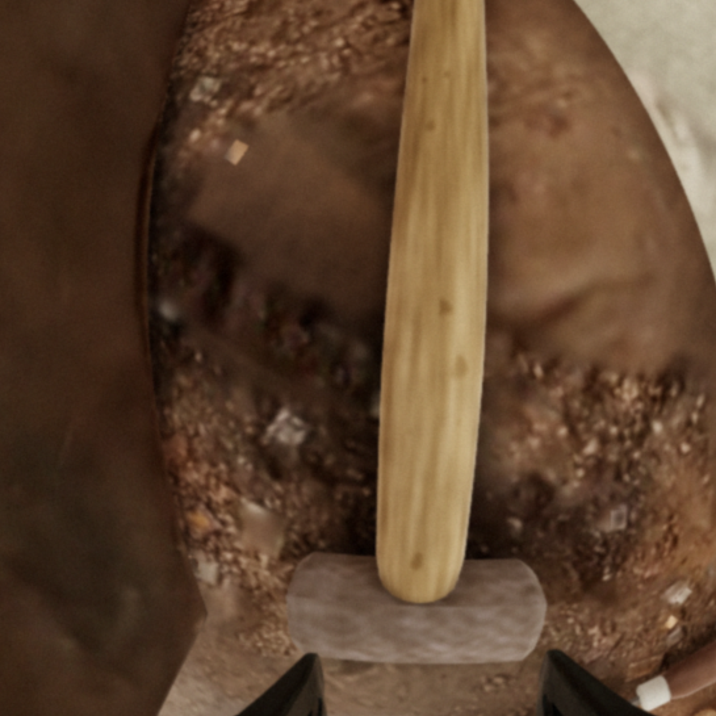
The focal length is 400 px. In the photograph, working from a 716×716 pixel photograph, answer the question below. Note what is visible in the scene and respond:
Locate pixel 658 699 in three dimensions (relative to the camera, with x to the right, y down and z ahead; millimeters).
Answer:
(180, 211, 130)

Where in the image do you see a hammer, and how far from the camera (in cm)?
[451,150], 11.1 cm

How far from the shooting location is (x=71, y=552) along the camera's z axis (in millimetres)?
96

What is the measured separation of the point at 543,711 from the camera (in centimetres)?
6.3

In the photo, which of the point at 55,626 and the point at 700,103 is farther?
the point at 700,103

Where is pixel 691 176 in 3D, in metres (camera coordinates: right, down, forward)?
(0.141, -0.086, 0.120)

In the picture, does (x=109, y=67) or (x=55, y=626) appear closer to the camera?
(x=55, y=626)

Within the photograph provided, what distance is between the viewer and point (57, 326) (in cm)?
10.0

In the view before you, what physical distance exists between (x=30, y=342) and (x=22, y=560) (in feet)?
0.198

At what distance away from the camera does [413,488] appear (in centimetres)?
12.0

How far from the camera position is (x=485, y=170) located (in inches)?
4.61

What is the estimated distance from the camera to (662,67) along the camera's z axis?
0.115 metres

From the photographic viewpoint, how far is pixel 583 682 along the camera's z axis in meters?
0.056

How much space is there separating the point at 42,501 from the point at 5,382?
0.036 m

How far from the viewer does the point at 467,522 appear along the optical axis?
129mm

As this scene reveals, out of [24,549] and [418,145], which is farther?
[418,145]

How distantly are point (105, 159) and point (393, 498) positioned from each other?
6.29 inches

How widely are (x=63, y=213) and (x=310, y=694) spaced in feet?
0.491
